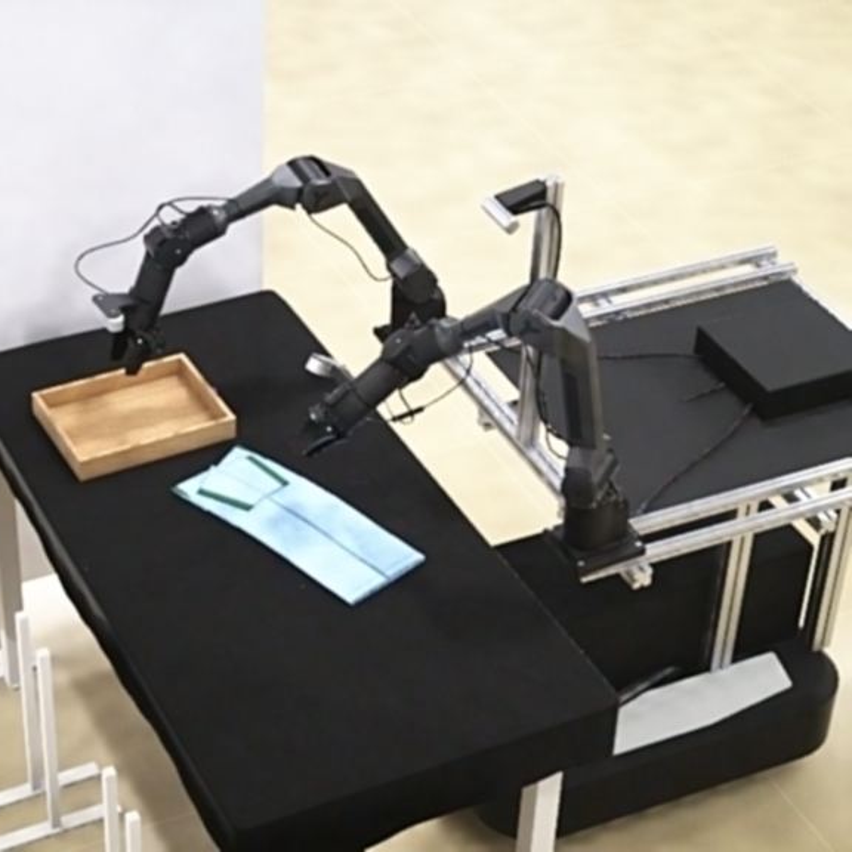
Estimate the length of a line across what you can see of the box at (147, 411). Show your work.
Physical size ≈ 28.7 cm
Edge pixels: (51, 438), (217, 392)
Apparent size = √((217 − 51)² + (438 − 392)²) = 172 px
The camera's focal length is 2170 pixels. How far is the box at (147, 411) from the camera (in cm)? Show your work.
Depth = focal length × physical size ÷ apparent size = 2170 × 28.7 ÷ 172 = 362.1 cm
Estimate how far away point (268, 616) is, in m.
3.214
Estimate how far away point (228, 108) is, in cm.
372.3
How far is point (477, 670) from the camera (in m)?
3.123
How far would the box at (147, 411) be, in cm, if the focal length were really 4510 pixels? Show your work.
Depth = focal length × physical size ÷ apparent size = 4510 × 28.7 ÷ 172 = 752.5 cm
